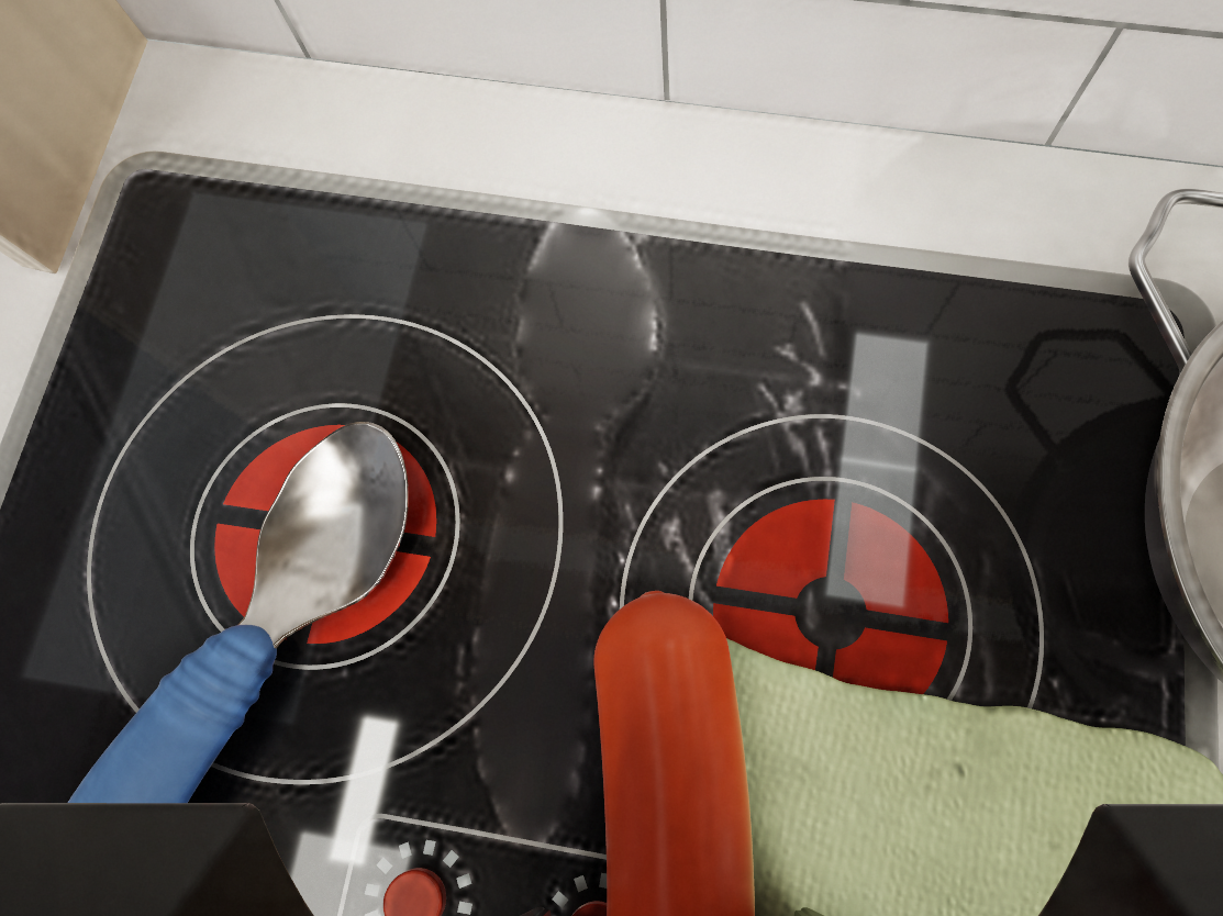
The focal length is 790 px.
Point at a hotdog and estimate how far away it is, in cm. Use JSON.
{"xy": [685, 886], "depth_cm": 13.0}
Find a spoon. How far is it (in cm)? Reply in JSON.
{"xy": [173, 740], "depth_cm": 15.2}
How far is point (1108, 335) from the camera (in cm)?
18.5
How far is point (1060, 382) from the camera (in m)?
0.182
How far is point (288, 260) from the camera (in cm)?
19.5
